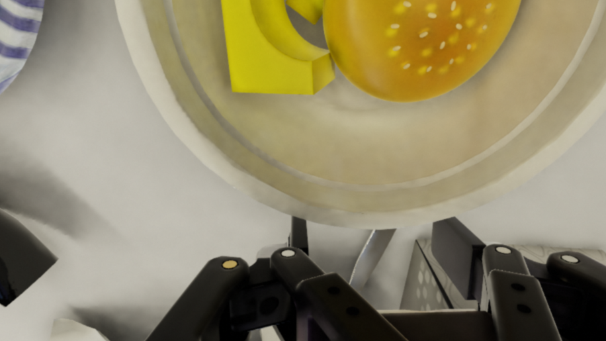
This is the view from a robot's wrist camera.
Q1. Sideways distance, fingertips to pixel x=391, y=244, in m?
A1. right: 0.019m

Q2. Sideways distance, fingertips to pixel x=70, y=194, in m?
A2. left: 0.151m

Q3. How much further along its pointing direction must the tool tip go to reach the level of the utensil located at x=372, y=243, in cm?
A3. 2.0cm

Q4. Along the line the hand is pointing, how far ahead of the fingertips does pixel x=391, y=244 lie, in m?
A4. 0.025m

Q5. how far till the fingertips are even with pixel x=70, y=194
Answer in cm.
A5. 2.3cm

